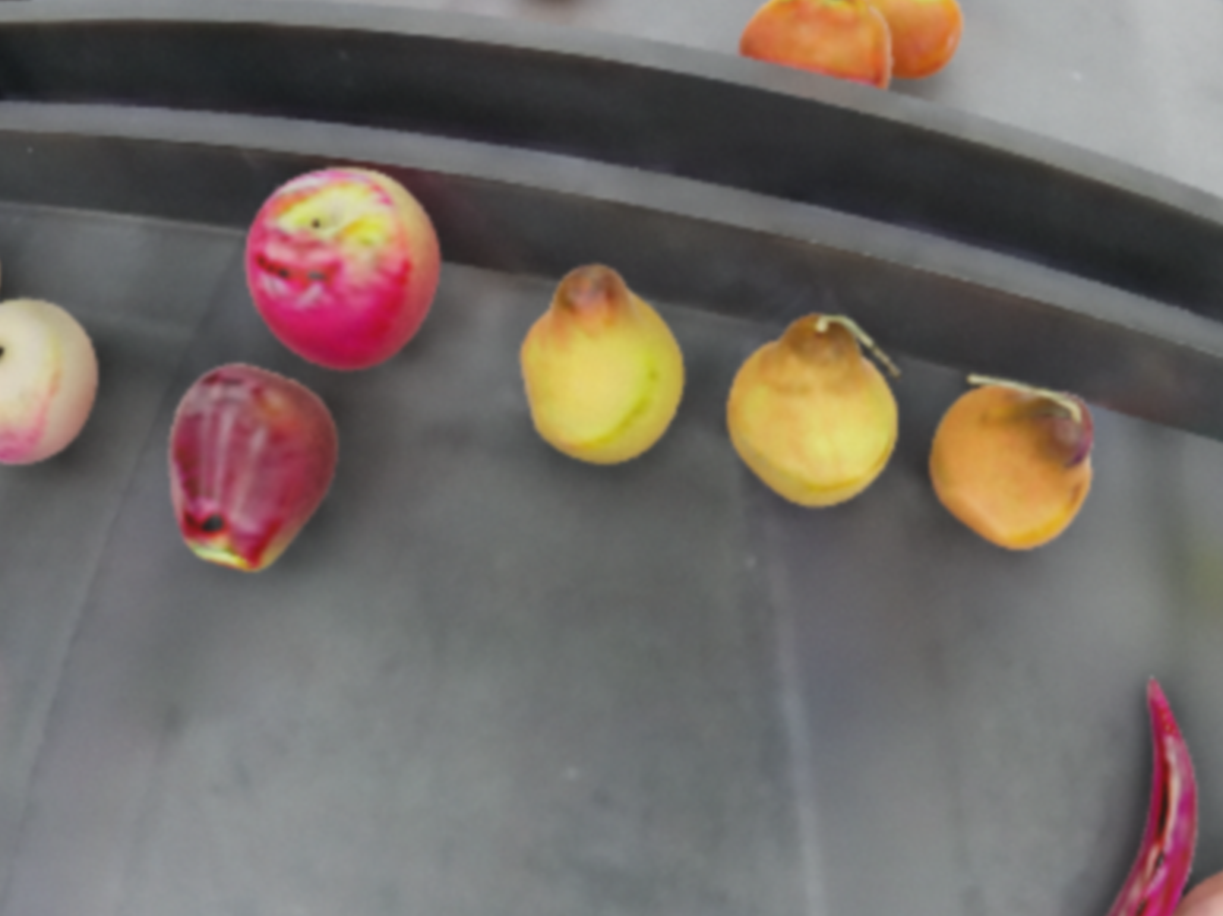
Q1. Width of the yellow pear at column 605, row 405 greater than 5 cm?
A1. yes

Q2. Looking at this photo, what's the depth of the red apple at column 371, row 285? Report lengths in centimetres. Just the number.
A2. 38.3

